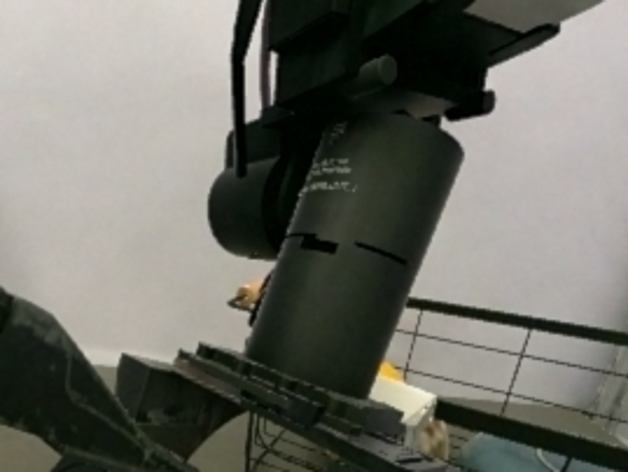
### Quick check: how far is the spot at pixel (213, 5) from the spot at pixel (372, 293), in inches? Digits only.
22.1

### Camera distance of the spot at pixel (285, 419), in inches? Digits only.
5.2

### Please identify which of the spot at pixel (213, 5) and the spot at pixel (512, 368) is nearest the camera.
spot at pixel (213, 5)

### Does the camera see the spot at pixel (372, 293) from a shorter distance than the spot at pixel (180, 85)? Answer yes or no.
yes

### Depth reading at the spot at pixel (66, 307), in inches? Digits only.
24.3

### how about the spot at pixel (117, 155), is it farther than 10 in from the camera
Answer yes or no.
yes

